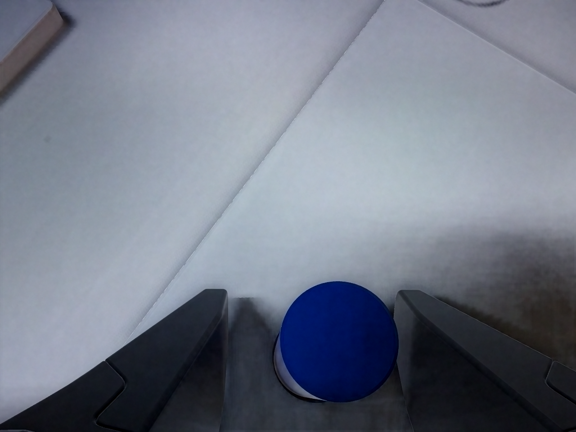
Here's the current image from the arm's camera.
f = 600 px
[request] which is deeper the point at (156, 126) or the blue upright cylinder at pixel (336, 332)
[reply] the point at (156, 126)
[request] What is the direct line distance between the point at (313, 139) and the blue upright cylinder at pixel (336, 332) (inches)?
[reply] 2.3 inches
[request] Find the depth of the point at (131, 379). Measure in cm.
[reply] 6.8 centimeters
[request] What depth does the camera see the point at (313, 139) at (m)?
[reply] 0.128 meters
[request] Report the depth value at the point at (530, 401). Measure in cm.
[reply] 6.4 centimeters
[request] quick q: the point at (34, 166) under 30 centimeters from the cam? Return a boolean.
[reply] true
